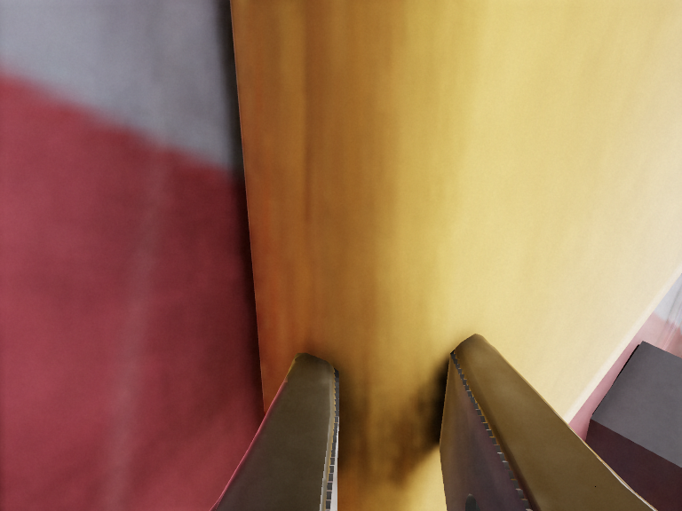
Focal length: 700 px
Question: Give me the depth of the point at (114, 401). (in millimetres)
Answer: 75 mm.

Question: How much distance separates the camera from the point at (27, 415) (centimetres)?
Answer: 6.7 cm.

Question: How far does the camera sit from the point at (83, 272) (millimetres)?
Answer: 66 mm.

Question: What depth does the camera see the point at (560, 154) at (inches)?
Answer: 3.2 in.

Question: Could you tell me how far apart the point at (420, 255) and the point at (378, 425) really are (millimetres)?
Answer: 24 mm.

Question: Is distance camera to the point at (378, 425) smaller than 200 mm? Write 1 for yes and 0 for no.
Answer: 1

